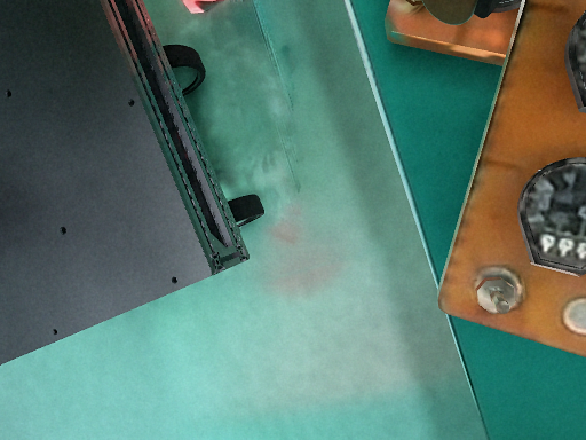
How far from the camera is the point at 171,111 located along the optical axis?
2.232ft

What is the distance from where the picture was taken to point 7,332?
2.248ft

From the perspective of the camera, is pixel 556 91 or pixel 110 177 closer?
pixel 556 91

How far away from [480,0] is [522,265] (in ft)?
0.22

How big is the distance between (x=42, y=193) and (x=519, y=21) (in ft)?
2.27

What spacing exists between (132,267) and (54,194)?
0.17 metres

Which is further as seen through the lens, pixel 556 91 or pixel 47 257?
pixel 47 257

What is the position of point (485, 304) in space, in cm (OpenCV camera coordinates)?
(5.2, 2.2, 11.1)

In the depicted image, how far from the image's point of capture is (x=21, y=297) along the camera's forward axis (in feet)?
2.20

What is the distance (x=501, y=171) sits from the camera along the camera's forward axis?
0.362 ft

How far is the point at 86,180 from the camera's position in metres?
0.61

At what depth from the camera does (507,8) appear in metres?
0.14

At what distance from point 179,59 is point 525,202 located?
84.4 centimetres

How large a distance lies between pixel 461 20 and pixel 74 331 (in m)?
0.70

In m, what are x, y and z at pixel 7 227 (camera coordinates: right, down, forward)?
(-0.459, 0.012, 0.666)

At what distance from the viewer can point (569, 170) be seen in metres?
0.10

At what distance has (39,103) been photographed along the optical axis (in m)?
0.63

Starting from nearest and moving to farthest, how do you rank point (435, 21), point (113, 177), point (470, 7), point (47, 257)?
point (470, 7)
point (435, 21)
point (113, 177)
point (47, 257)

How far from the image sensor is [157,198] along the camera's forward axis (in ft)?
1.91

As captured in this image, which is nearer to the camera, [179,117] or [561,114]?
[561,114]

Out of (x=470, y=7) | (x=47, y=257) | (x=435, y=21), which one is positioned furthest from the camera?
(x=47, y=257)

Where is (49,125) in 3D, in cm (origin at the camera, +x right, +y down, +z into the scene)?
(-36.7, -14.2, 62.5)
